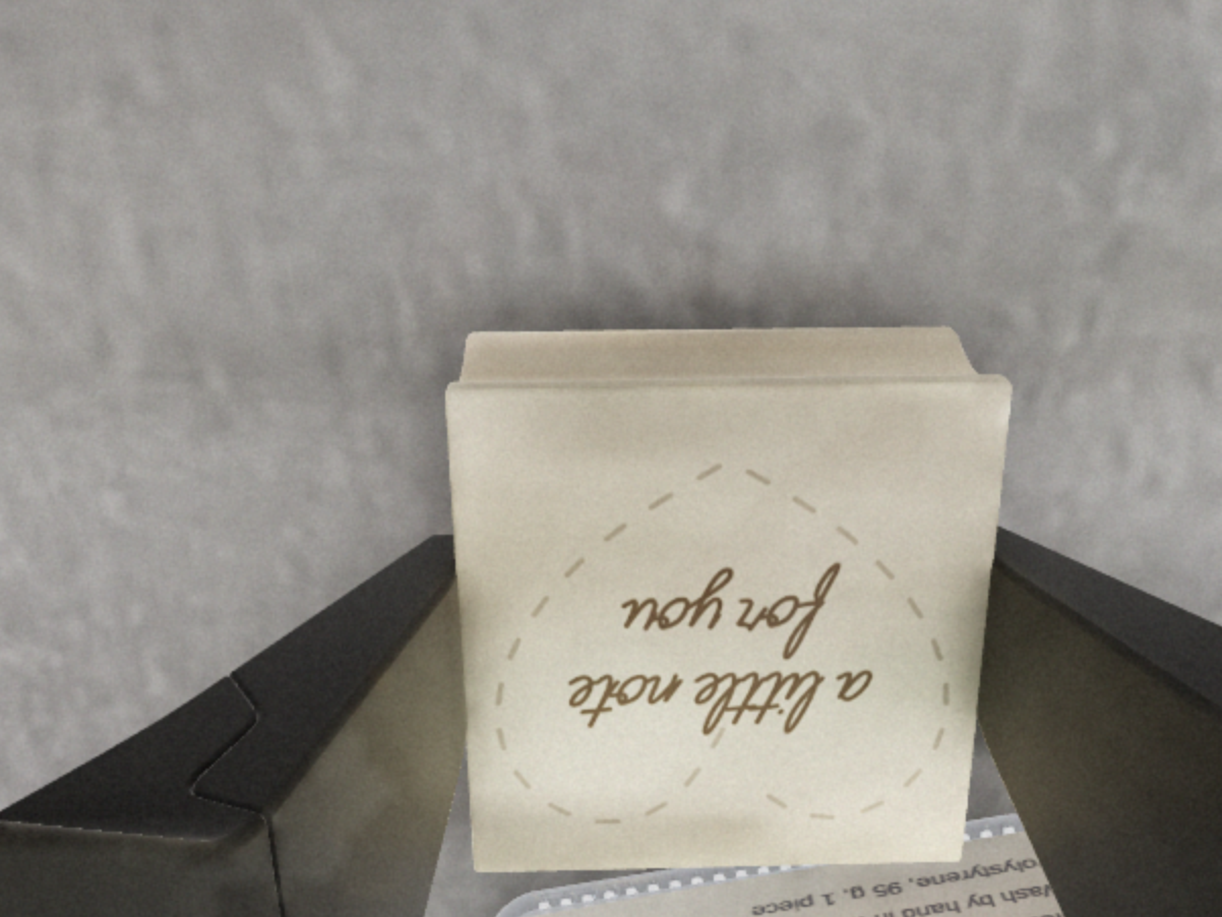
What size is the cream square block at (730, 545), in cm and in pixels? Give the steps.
True size: about 5.3 cm
Endpoints: (727, 329), (735, 865)
Apparent size = sqrt((735 - 727)^2 + (865 - 329)^2) = 536 px
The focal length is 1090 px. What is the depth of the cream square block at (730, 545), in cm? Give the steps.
Depth = focal length * true size / apparent size = 1090 * 5.3 / 536 = 10.8 cm
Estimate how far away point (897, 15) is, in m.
0.121
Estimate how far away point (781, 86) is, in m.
0.123
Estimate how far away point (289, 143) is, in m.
0.127
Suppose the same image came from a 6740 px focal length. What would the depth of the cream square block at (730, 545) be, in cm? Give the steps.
Depth = focal length * true size / apparent size = 6740 * 5.3 / 536 = 66.6 cm
